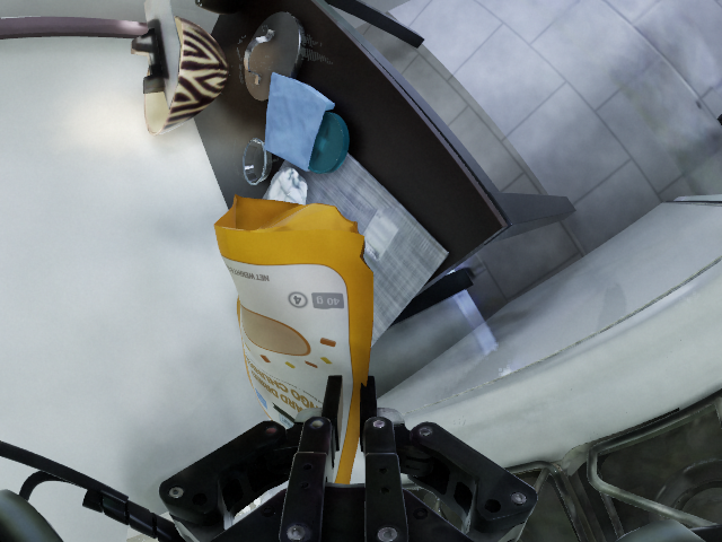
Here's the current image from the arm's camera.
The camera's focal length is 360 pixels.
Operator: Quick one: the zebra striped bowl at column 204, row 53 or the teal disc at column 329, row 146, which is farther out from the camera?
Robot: The zebra striped bowl
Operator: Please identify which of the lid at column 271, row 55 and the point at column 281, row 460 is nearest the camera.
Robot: The point at column 281, row 460
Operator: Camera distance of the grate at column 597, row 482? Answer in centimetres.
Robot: Roughly 17.0 centimetres
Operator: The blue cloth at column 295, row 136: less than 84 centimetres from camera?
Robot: Yes
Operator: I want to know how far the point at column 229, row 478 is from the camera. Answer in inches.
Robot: Roughly 4.3 inches
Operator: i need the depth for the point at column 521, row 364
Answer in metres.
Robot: Roughly 0.277 metres
